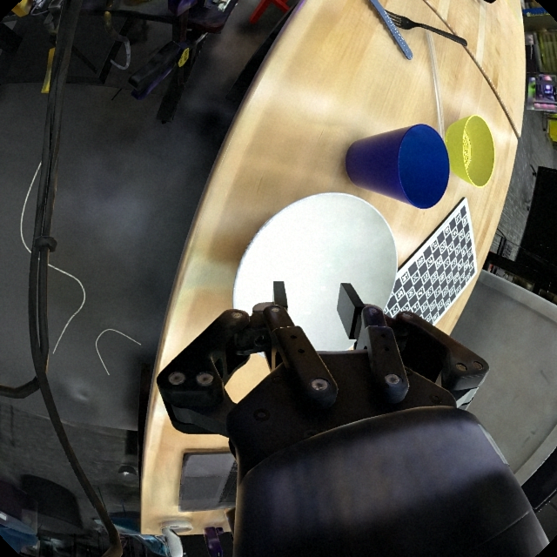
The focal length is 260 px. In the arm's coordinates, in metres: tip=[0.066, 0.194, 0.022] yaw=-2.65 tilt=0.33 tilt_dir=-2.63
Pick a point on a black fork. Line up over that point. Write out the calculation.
Black fork: pixel (404, 20)
Where the gripper would land: (266, 255)
Error right in the picture ≈ 0.196 m
Error up in the picture ≈ 0.348 m
Picture right, in the arm's axes = (cos(yaw), sin(yaw)) = (cos(-2.65), sin(-2.65)) = (-0.882, -0.472)
Picture up, in the arm's axes = (-sin(yaw), cos(yaw)) = (0.472, -0.882)
Move = error right · picture right + error up · picture up = 0.196 · (-0.882, -0.472) + 0.348 · (0.472, -0.882) = (-0.009, -0.399) m
Target = tip + move = (0.066, 0.194) + (-0.009, -0.399) = (0.057, -0.205) m
Length of the move = √((-0.009)² + (-0.399)²) = 0.399 m
Lined up before the move (within 0.02 m)? 0.399 ≥ 0.02, so no
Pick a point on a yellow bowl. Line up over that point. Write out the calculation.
Yellow bowl: pixel (476, 154)
Where the gripper would land: (266, 255)
Error right in the picture ≈ 0.385 m
Error up in the picture ≈ 0.170 m
Picture right, in the arm's axes = (cos(yaw), sin(yaw)) = (cos(-2.65), sin(-2.65)) = (-0.882, -0.472)
Picture up, in the arm's axes = (-sin(yaw), cos(yaw)) = (0.472, -0.882)
Move = error right · picture right + error up · picture up = 0.385 · (-0.882, -0.472) + 0.170 · (0.472, -0.882) = (-0.259, -0.332) m
Target = tip + move = (0.066, 0.194) + (-0.259, -0.332) = (-0.193, -0.138) m
Length of the move = √((-0.259)² + (-0.332)²) = 0.421 m
Lined up before the move (within 0.02 m)? 0.421 ≥ 0.02, so no
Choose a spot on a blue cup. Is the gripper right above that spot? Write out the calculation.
Blue cup: pixel (423, 164)
Where the gripper would land: (266, 255)
Error right in the picture ≈ 0.164 m
Error up in the picture ≈ 0.109 m
Picture right, in the arm's axes = (cos(yaw), sin(yaw)) = (cos(-2.65), sin(-2.65)) = (-0.882, -0.472)
Picture up, in the arm's axes = (-sin(yaw), cos(yaw)) = (0.472, -0.882)
Move = error right · picture right + error up · picture up = 0.164 · (-0.882, -0.472) + 0.109 · (0.472, -0.882) = (-0.093, -0.174) m
Target = tip + move = (0.066, 0.194) + (-0.093, -0.174) = (-0.027, 0.020) m
Length of the move = √((-0.093)² + (-0.174)²) = 0.197 m
Lined up (within 0.02 m)? 0.197 ≥ 0.02, so no
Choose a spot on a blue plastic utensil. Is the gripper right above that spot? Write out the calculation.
Blue plastic utensil: pixel (402, 43)
Where the gripper would land: (266, 255)
Error right in the picture ≈ 0.189 m
Error up in the picture ≈ 0.299 m
Picture right, in the arm's axes = (cos(yaw), sin(yaw)) = (cos(-2.65), sin(-2.65)) = (-0.882, -0.472)
Picture up, in the arm's axes = (-sin(yaw), cos(yaw)) = (0.472, -0.882)
Move = error right · picture right + error up · picture up = 0.189 · (-0.882, -0.472) + 0.299 · (0.472, -0.882) = (-0.026, -0.353) m
Target = tip + move = (0.066, 0.194) + (-0.026, -0.353) = (0.040, -0.159) m
Length of the move = √((-0.026)² + (-0.353)²) = 0.354 m
Lined up (within 0.02 m)? 0.354 ≥ 0.02, so no
